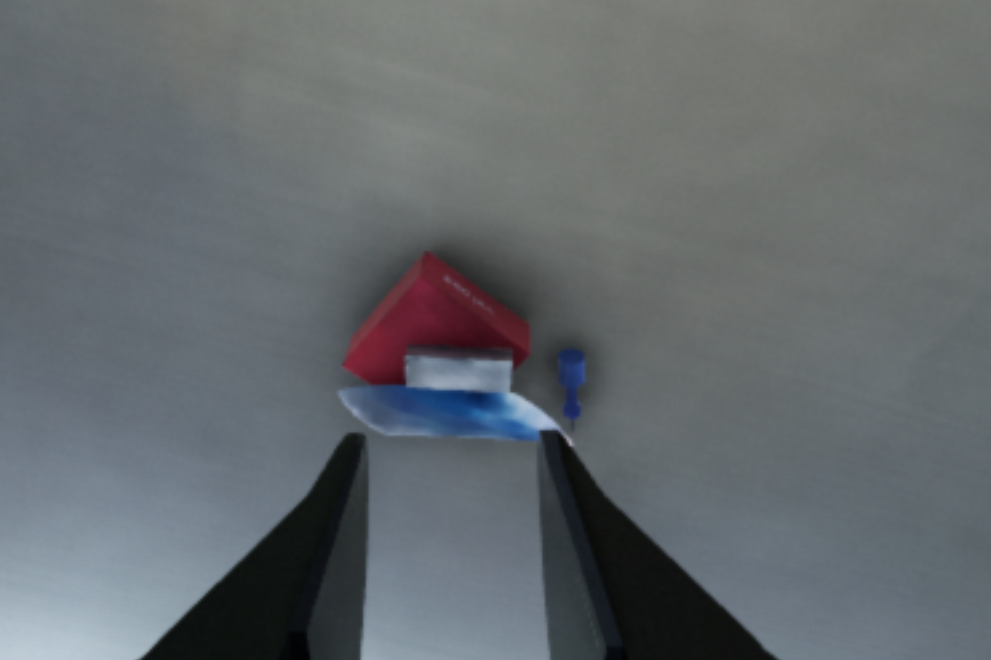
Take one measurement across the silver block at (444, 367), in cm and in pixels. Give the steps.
Actual size ≈ 2.9 cm
Endpoints: (406, 365), (509, 371)
Apparent size = √((509 − 406)² + (371 − 365)²) = 103 px
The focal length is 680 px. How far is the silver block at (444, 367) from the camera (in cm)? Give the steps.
Distance = focal length × actual size ÷ apparent size = 680 × 2.9 ÷ 103 = 19.1 cm
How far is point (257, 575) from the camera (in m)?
0.12
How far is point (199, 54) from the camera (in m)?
0.17
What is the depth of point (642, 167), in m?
0.18
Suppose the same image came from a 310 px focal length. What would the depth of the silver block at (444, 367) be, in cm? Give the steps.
Distance = focal length × actual size ÷ apparent size = 310 × 2.9 ÷ 103 = 8.7 cm
